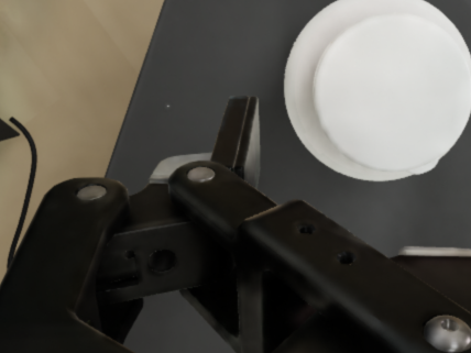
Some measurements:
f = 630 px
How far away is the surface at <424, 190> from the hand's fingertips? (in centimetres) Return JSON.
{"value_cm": 9.4}
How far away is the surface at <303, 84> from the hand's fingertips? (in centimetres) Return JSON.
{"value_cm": 3.3}
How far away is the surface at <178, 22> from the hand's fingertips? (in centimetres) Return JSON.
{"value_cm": 11.9}
